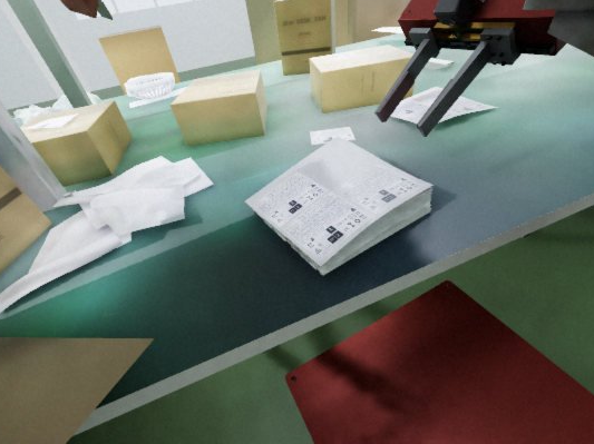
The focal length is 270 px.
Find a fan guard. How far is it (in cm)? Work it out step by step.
Position in the image: (171, 81)
Opposite edges: (129, 91), (174, 82)
Span in pixels = √((174 - 129)² + (91 - 82)²) = 46 px
True span ≈ 15.4 cm
Depth = focal length · true span / span in pixels = 270 · 15.4 / 46 = 90.4 cm
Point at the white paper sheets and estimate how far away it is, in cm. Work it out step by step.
Position in the image: (158, 205)
Opposite edges: (99, 216), (183, 204)
Span in pixels = √((183 - 99)² + (216 - 204)²) = 85 px
True span ≈ 11.6 cm
Depth = focal length · true span / span in pixels = 270 · 11.6 / 85 = 36.8 cm
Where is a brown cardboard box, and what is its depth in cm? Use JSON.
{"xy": [196, 109], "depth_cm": 54.5}
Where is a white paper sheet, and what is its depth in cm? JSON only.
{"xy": [154, 175], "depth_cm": 47.7}
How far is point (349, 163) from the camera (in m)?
0.360
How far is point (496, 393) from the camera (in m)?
0.597
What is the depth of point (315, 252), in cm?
26.4
